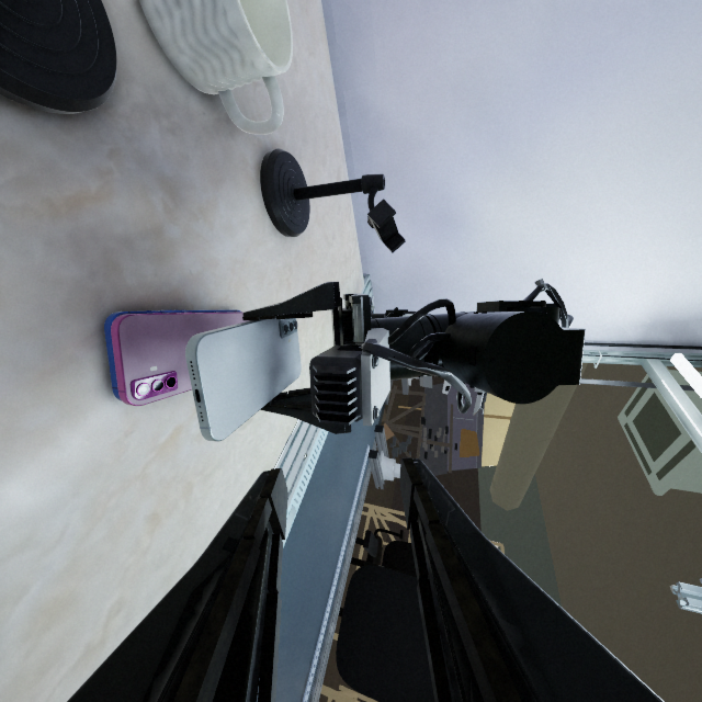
Input: What's the straight-line gap from fingertip to the spot at pixel (x=171, y=111), in millimeters?
Output: 336 millimeters
Input: vertical offset of the black phone stand located at (x=280, y=181) from the tool axis in the gripper frame, in millimeters?
Output: 85 millimeters up
Input: I need the approach-axis distance from the fingertips to the mug located at (x=199, y=38). Give it in millimeters.
Output: 270 millimeters
Input: Is it a move to the right to line the TCP up with the black phone stand located at (x=280, y=181)? Return a boolean.
Output: false
Input: Is the mug located at (x=199, y=38) left or right of the robot hand?
Output: left
Input: From the wrist camera, does the spot at pixel (x=129, y=461) show up left or right of the gripper?
Output: left
Input: How far is the black phone stand located at (x=280, y=181) beyond where the jaws currently end, along the gripper axis, in millimeters?
Output: 386 millimeters
